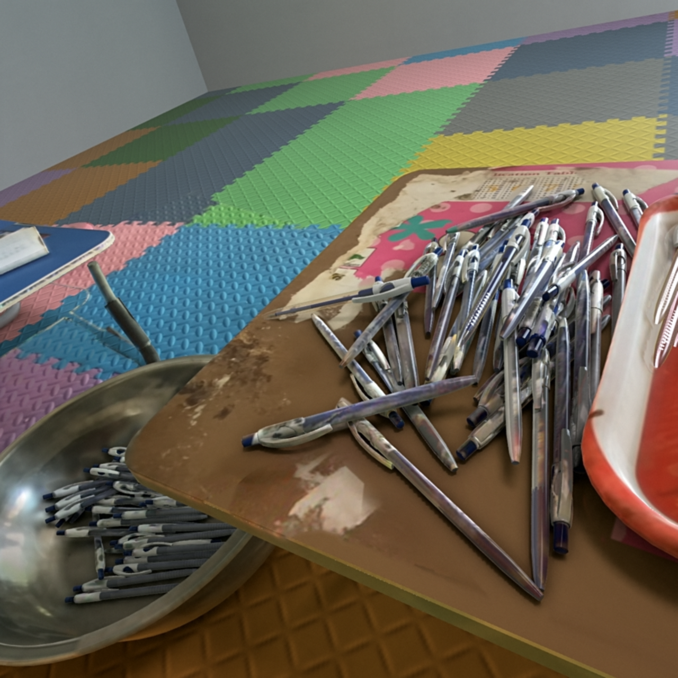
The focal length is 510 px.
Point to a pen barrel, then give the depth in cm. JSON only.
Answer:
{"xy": [666, 293], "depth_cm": 30.3}

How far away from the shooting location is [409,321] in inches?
14.57

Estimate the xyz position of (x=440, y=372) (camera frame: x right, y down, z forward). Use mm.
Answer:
(62, 20, 311)

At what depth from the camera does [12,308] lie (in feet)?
3.972

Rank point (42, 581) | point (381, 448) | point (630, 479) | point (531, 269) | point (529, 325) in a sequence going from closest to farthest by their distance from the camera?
point (630, 479)
point (381, 448)
point (529, 325)
point (531, 269)
point (42, 581)

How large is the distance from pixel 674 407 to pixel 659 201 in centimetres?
19.4

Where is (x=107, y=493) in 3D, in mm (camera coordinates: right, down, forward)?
(-297, 199, 651)

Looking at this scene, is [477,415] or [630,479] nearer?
[630,479]

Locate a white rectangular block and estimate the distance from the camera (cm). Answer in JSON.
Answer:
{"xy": [25, 247], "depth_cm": 83.0}

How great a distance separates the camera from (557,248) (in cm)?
38.3

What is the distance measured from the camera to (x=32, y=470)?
0.653 meters

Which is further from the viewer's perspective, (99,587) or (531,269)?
(99,587)

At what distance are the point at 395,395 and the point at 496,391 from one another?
0.059 metres

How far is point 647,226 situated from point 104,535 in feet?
2.101

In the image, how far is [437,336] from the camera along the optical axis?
33.2 centimetres

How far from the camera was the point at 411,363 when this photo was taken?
1.065ft

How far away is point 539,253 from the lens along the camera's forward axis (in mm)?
403

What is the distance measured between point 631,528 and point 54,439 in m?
0.696

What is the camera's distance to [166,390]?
736 millimetres
